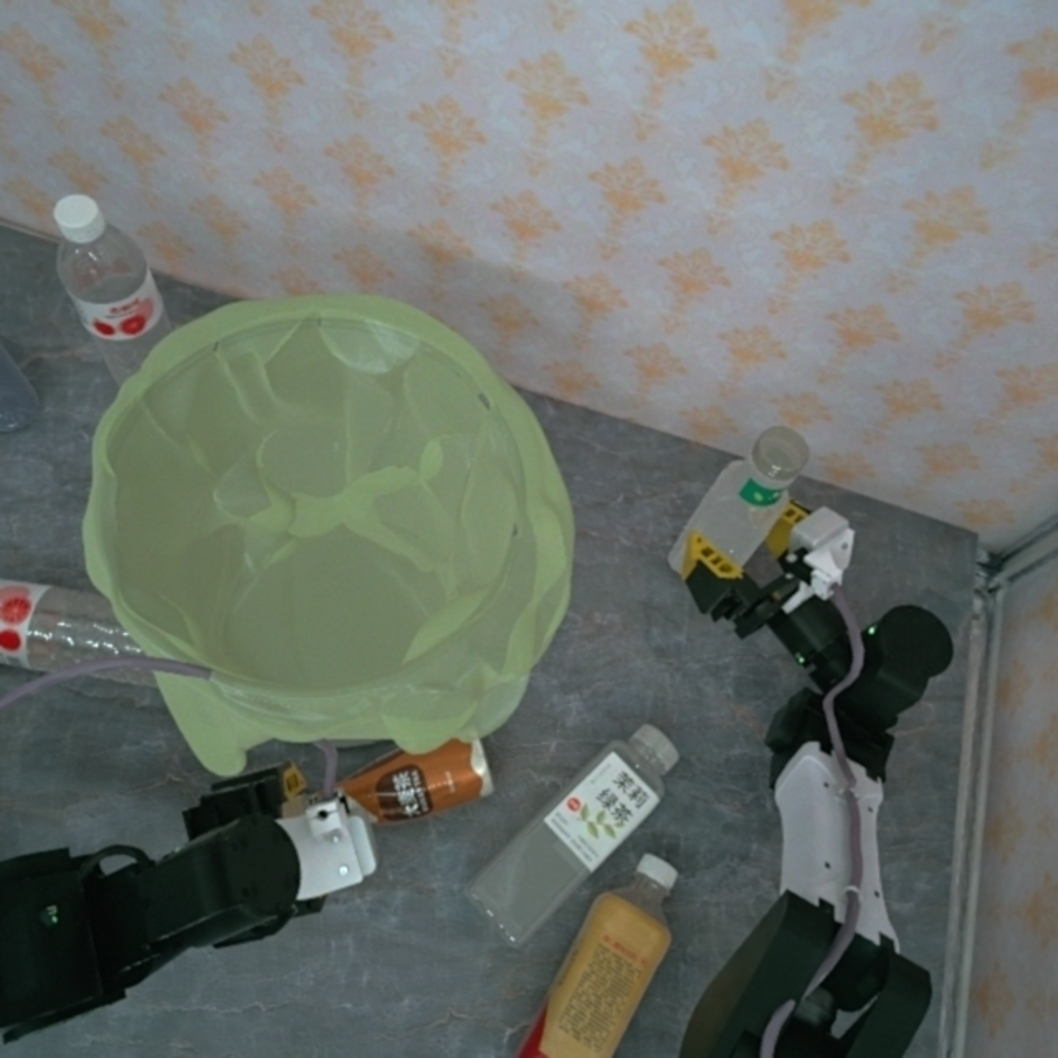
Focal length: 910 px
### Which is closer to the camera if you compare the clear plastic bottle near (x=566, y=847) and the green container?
clear plastic bottle

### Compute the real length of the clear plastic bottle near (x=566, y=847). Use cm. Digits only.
19.0

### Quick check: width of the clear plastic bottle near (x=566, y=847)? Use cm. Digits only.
5.9

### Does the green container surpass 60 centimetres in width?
no

